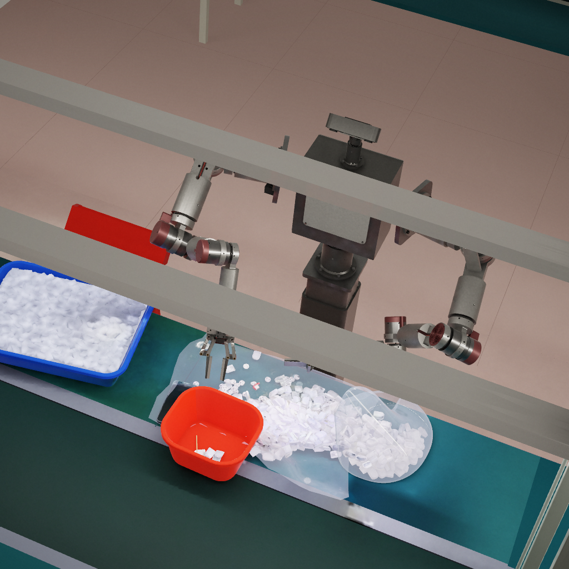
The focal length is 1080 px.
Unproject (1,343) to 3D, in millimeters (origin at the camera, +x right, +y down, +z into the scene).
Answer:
(-831, 172, 3167)

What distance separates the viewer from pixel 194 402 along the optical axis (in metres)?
3.08

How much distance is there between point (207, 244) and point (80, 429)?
0.66 metres

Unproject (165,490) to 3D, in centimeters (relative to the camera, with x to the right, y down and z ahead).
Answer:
(-32.7, 56.5, 296.4)

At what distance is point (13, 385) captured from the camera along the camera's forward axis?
125.07 inches

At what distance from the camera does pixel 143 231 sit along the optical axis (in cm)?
373.4

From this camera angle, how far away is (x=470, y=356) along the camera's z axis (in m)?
3.04

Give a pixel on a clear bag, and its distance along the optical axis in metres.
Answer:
(391, 433), 3.000 metres

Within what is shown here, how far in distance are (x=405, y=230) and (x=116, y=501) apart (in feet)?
3.71

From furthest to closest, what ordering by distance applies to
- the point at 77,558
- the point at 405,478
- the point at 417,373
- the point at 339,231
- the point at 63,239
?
the point at 339,231
the point at 405,478
the point at 77,558
the point at 63,239
the point at 417,373

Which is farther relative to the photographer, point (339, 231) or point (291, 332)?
point (339, 231)

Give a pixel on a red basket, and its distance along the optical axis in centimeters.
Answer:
(240, 425), 308.0 centimeters

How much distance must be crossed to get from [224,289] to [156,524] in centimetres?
104.4

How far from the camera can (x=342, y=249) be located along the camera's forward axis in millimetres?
3327

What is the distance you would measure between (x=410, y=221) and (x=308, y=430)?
100.9 centimetres

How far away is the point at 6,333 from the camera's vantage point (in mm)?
3202

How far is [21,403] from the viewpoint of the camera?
3.14m

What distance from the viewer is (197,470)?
2.99 meters

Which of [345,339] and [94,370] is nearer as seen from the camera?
[345,339]
